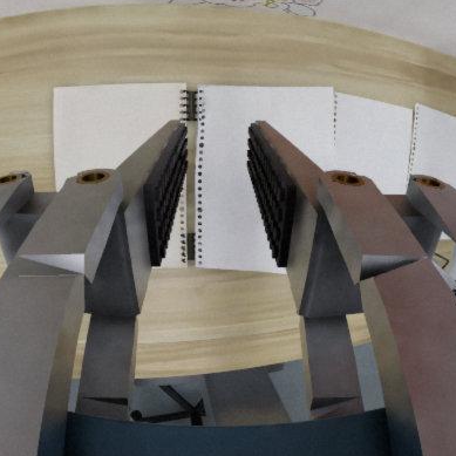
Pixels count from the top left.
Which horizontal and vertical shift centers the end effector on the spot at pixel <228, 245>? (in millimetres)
16 mm to the right, 196 mm down.
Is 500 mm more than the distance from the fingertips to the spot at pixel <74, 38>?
Yes.
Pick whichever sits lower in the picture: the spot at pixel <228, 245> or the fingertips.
The spot at pixel <228, 245>.
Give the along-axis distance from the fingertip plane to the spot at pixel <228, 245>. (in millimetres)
Roughly 238 mm.
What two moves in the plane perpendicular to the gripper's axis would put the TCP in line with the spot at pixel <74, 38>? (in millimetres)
196 mm to the left, 86 mm up.
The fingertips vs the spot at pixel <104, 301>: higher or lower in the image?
Higher.
